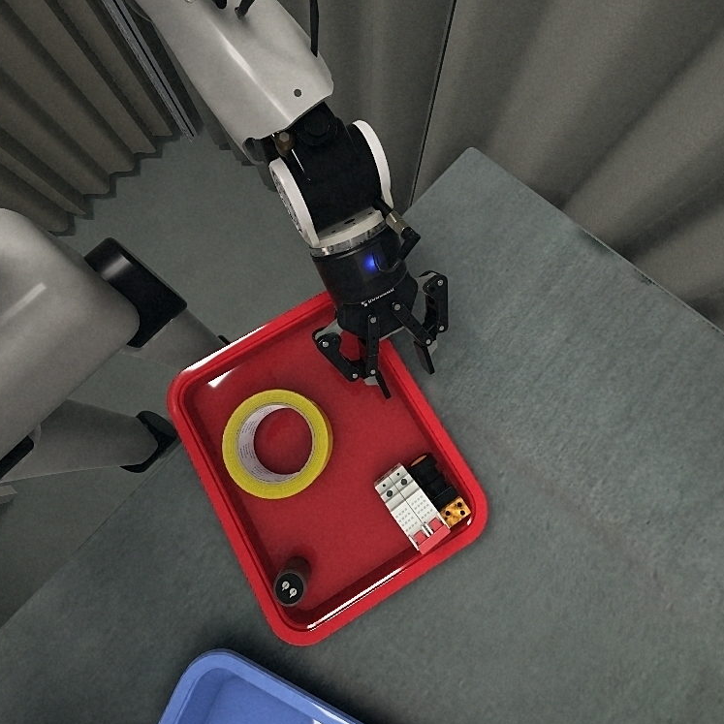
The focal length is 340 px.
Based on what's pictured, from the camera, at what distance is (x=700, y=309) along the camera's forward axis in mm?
502

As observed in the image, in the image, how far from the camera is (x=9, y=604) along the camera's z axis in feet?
3.389

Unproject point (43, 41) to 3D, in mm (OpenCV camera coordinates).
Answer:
(-883, -886, 922)

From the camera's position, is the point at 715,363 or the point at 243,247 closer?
the point at 715,363

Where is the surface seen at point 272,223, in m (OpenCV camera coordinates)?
(-0.343, -0.530, 1.284)

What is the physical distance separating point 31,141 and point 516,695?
171.2 centimetres

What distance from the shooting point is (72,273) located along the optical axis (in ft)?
1.081

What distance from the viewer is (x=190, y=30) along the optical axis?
21.4cm

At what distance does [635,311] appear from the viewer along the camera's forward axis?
426 millimetres

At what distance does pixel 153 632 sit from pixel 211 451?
0.197m

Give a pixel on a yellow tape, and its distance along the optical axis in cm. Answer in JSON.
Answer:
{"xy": [248, 480], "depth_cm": 33.7}

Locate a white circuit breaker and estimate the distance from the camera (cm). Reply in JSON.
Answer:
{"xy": [426, 521], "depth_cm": 32.2}

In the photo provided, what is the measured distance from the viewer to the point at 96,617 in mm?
360

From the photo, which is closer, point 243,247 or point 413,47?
point 413,47

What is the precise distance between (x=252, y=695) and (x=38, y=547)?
1202mm

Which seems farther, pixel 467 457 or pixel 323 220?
pixel 467 457

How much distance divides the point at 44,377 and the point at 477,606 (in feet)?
1.702

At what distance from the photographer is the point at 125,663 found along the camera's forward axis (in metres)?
0.352

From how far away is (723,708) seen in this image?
0.345m
